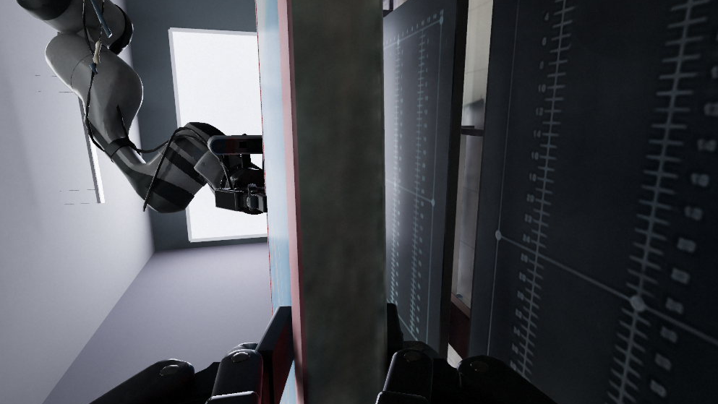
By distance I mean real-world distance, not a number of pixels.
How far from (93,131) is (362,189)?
76.6 cm

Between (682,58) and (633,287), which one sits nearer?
(682,58)

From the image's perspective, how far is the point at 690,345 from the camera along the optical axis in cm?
23.4

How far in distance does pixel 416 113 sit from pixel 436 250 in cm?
21.7

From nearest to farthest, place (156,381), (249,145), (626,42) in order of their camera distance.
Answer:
1. (156,381)
2. (626,42)
3. (249,145)

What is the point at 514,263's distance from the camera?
15.45 inches

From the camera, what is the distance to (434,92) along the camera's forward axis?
0.542 metres

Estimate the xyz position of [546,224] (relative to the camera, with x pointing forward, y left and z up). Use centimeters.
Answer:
(34.5, -17.0, -2.0)

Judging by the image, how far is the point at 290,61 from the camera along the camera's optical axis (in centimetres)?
9.8

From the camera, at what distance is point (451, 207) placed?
530 mm

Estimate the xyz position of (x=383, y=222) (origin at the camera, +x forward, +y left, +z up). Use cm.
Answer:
(11.1, -0.7, -0.6)

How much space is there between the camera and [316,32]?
0.099 m

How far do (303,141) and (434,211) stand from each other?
47.8 centimetres

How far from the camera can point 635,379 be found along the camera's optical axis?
10.66 inches

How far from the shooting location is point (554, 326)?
0.343 m

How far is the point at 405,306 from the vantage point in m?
0.701

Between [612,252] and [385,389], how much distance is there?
25.8 centimetres

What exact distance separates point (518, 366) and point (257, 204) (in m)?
0.371

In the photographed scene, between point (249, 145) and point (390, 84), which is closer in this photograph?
point (249, 145)

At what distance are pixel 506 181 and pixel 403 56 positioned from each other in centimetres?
34.3

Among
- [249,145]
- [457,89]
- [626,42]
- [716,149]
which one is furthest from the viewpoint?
[249,145]

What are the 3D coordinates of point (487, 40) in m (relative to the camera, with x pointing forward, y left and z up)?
(1.773, -0.600, 0.756)

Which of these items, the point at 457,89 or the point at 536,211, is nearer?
the point at 536,211
